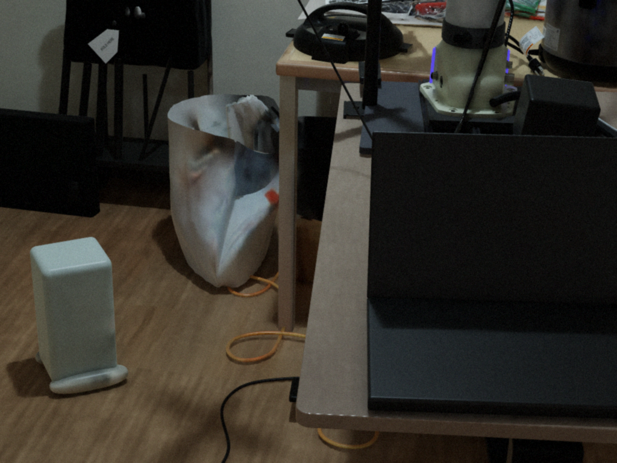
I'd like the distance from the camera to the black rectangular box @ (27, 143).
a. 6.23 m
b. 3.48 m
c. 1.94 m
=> b
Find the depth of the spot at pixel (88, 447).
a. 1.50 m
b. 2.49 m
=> b
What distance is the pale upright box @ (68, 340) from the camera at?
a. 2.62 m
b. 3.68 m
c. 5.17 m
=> a
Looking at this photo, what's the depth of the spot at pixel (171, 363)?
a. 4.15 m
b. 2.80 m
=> b
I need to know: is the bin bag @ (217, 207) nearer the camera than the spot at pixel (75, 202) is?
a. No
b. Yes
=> b
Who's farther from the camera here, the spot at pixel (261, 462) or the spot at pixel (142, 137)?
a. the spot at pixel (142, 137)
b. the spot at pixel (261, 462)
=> a
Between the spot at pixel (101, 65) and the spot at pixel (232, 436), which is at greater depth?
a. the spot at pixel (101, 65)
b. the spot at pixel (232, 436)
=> a
